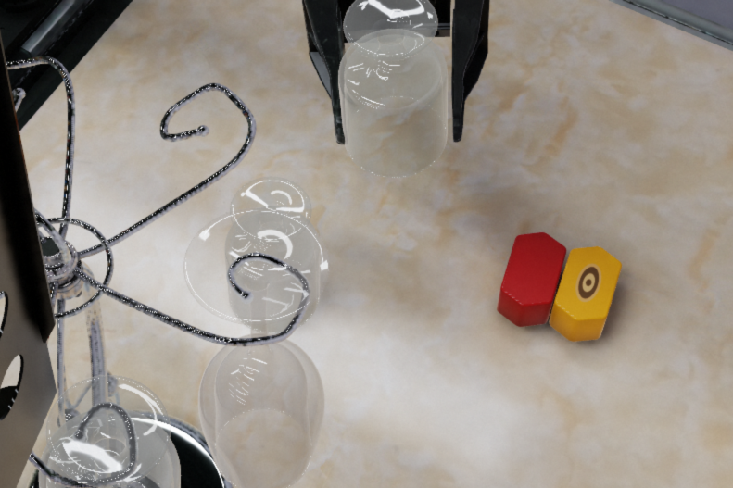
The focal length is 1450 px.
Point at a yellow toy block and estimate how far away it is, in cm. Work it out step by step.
Pixel: (573, 319)
Endpoints: (570, 340), (600, 247)
Size in pixels = √((600 − 570)² + (340 − 247)²) = 98 px
Actual size ≈ 7.2 cm
Distance from the camera = focal length × actual size ÷ size in pixels = 1450 × 7.2 ÷ 98 = 106.5 cm
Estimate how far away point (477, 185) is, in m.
1.12
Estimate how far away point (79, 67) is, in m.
1.20
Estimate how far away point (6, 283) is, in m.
0.44
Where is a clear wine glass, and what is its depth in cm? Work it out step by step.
Pixel: (408, 73)
Endpoints: (339, 88), (447, 88)
Size in pixels = 447 − 339 = 108 px
Actual size ≈ 6.7 cm
Distance from the camera = focal length × actual size ÷ size in pixels = 1450 × 6.7 ÷ 108 = 90.0 cm
